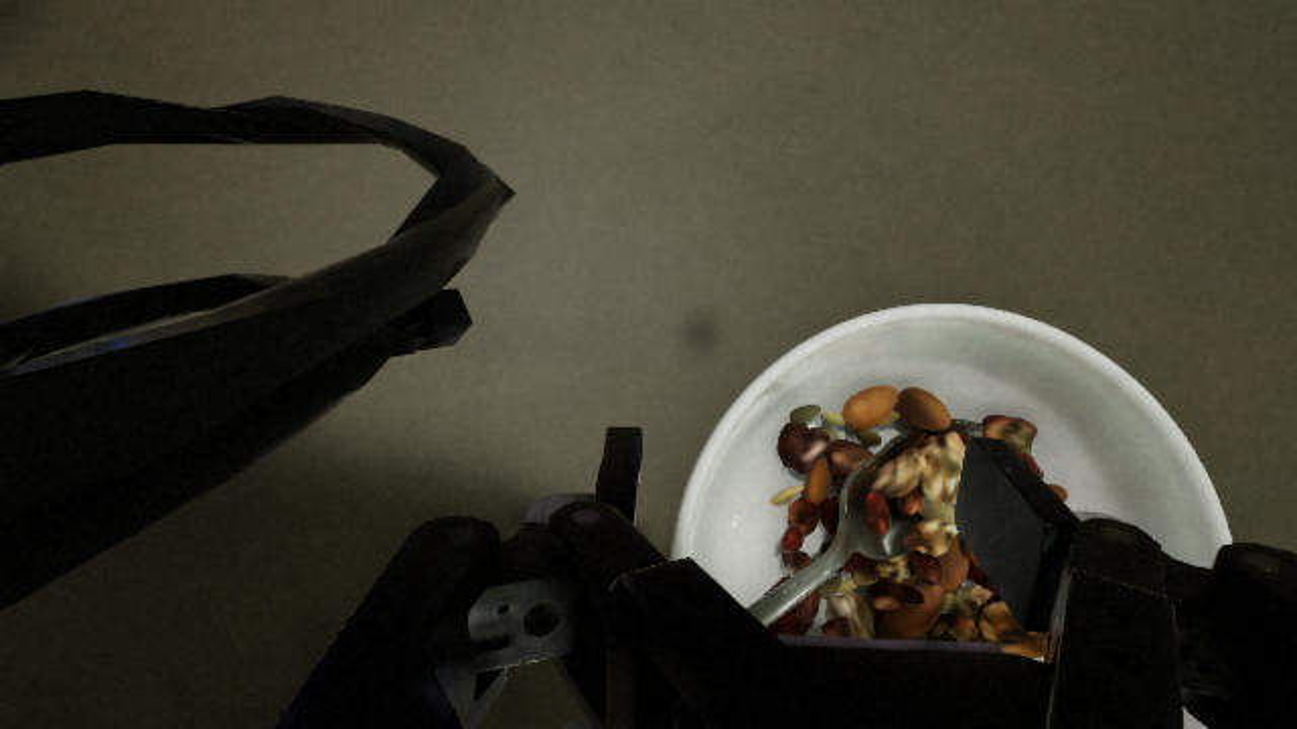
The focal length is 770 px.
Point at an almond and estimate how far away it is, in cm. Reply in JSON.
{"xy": [929, 418], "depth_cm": 25.1}
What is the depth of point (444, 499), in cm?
27.8
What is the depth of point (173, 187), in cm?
28.4
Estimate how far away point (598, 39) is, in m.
0.300
